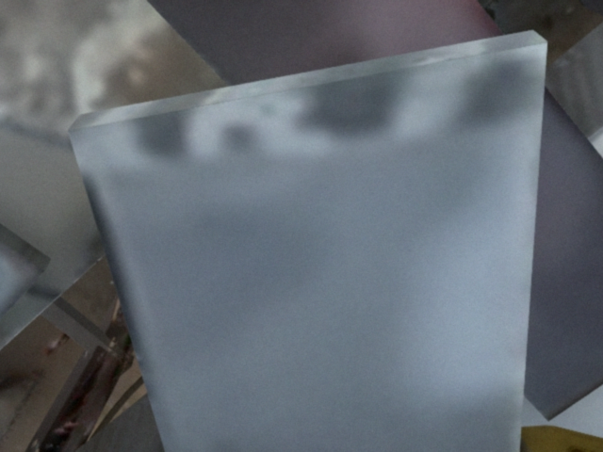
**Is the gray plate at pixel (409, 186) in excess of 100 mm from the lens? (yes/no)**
no

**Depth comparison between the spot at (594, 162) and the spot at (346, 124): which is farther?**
My answer is the spot at (594, 162).

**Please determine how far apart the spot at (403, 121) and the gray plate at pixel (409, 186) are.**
I'd say 7 mm.

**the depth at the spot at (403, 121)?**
It's roughly 65 mm from the lens.

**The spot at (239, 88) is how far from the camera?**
I'd say 67 mm.

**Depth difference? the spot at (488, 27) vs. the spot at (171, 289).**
About 45 mm further away.

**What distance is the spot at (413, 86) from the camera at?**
Roughly 64 mm from the viewpoint.

